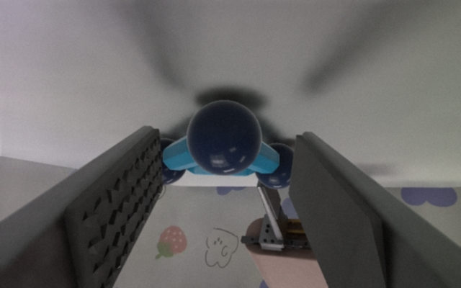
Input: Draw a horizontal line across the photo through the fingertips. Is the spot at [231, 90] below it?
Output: No.
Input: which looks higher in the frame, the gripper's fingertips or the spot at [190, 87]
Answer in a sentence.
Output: In the frame, the spot at [190, 87] appears higher than the gripper's fingertips.
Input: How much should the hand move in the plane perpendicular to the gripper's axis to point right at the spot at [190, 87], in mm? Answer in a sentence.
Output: Move 15 mm to the left and 25 mm up to align with the spot at [190, 87].
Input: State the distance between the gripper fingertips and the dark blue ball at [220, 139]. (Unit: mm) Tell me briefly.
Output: Looks like 9 mm.
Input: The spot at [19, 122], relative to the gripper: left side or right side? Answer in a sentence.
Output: It's left for the spot at [19, 122].
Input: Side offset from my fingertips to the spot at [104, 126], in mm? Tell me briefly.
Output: Should be 80 mm to the left.
